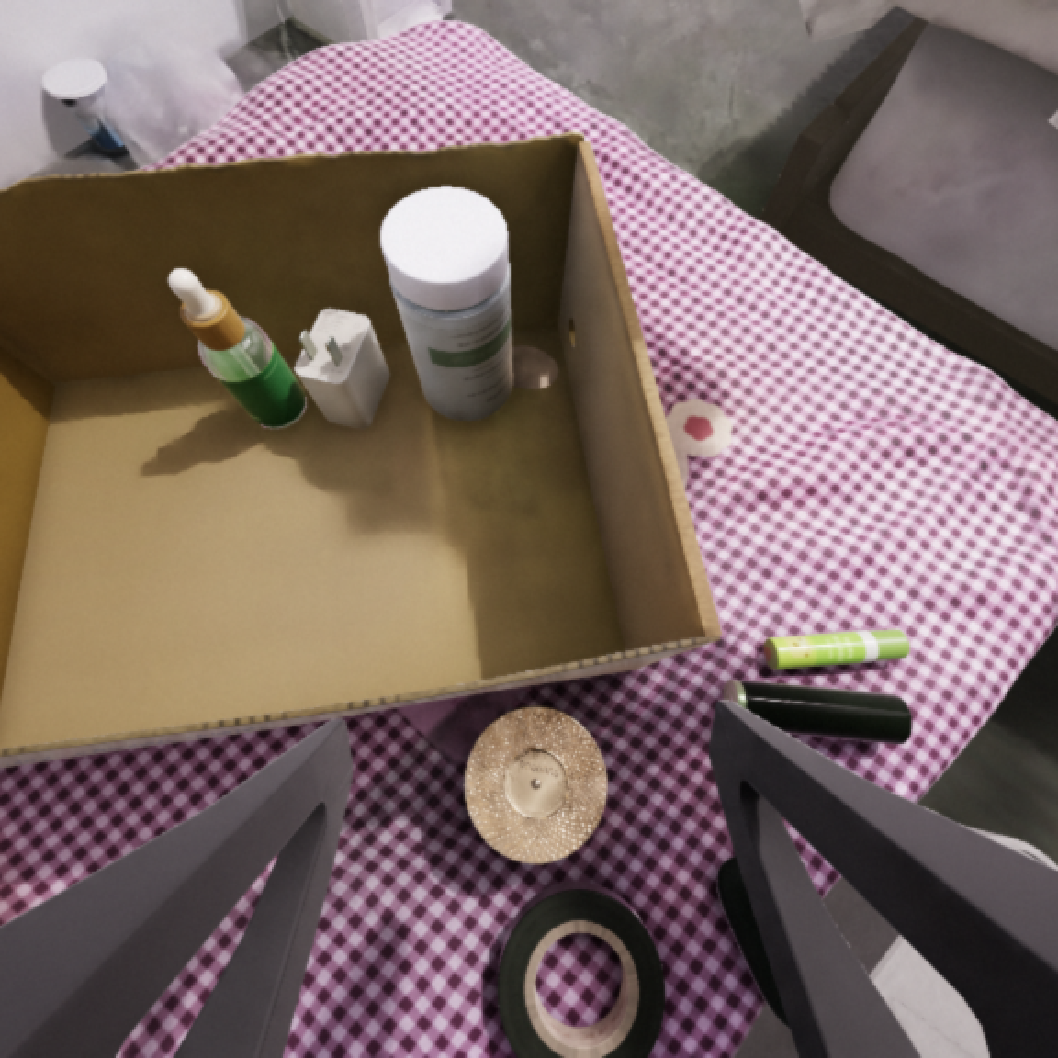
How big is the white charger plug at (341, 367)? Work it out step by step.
Real size ≈ 5.7 cm
Edges: (331, 422), (353, 312)
Apparent size = sqrt((353 - 331)^2 + (422 - 312)^2) = 112 px
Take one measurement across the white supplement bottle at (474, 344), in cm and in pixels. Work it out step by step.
Real size ≈ 4.8 cm
Edges: (411, 351), (512, 340)
Apparent size = sqrt((512 - 411)^2 + (351 - 340)^2) = 102 px
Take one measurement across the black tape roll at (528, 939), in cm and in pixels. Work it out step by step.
Real size ≈ 6.3 cm
Edges: (497, 969), (662, 969)
Apparent size = 662 - 497 = 165 px
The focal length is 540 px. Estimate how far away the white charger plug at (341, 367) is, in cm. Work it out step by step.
Depth = focal length * real size / apparent size = 540 * 5.7 / 112 = 27.5 cm
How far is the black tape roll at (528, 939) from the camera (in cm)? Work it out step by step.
Depth = focal length * real size / apparent size = 540 * 6.3 / 165 = 20.6 cm
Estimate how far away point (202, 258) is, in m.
0.242
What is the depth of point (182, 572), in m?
0.263
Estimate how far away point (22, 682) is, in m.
0.245
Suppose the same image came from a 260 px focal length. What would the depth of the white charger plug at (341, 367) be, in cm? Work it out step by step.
Depth = focal length * real size / apparent size = 260 * 5.7 / 112 = 13.2 cm
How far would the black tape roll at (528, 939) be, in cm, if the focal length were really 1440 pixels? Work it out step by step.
Depth = focal length * real size / apparent size = 1440 * 6.3 / 165 = 55.0 cm
